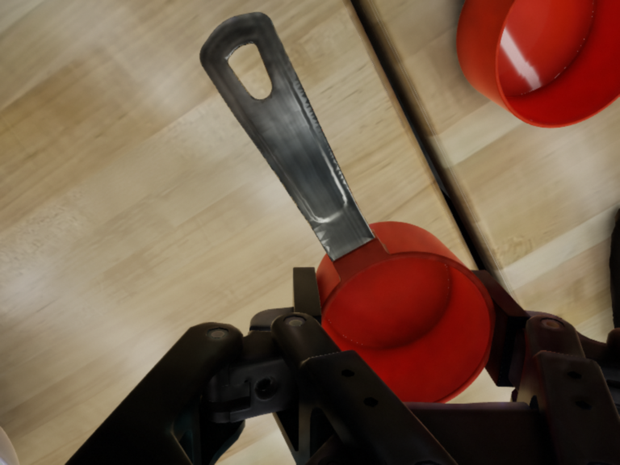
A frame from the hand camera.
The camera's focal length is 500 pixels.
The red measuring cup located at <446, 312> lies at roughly 175mm from the camera.
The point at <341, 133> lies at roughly 294mm from the camera.
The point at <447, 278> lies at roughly 173mm from the camera.
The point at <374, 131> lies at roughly 298mm from the camera.
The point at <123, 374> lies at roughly 360mm from the camera.
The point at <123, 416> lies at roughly 88mm from the camera.
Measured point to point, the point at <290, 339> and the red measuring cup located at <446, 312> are 81mm apart.
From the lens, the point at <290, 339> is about 113mm away.
